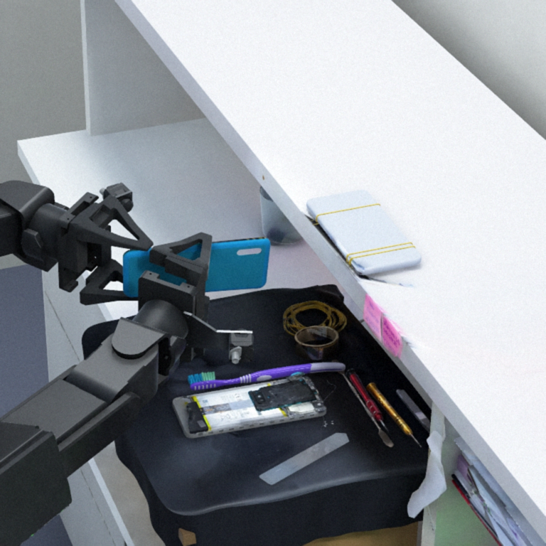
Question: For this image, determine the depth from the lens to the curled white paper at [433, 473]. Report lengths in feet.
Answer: 5.9 ft.

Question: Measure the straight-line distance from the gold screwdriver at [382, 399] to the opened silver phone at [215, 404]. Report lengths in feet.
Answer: 0.6 ft.

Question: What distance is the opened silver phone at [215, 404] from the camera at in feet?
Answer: 6.5 ft.

